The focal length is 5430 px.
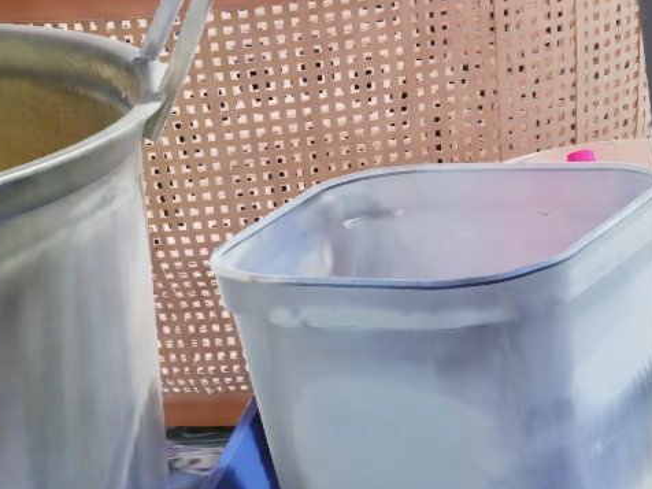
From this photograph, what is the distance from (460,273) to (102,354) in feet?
0.601

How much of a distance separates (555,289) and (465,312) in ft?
0.107

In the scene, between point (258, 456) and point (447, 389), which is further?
point (258, 456)

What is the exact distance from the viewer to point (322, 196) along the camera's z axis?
76.41 inches

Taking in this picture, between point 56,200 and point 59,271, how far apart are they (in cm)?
2.4

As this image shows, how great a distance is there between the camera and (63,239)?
5.872 feet

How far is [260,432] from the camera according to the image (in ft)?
6.557

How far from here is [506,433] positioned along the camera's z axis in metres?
1.813

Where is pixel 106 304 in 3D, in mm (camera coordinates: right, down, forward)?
(-73, 20, 1817)

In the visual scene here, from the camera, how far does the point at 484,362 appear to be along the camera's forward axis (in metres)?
1.804

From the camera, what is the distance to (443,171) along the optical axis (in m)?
1.945

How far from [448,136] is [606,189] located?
12.8 centimetres

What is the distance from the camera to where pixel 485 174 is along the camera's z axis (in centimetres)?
193.8

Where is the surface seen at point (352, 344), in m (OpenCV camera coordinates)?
(0.009, 0.034, 1.823)

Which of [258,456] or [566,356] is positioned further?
[258,456]

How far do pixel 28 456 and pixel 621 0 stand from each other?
0.385 m

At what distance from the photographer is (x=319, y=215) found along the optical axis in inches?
76.32

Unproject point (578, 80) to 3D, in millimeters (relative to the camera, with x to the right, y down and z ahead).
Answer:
(96, -62, 2056)

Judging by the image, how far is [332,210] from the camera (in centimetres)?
194.4

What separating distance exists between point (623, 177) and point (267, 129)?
0.166 m

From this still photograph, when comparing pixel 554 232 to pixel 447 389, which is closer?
pixel 447 389
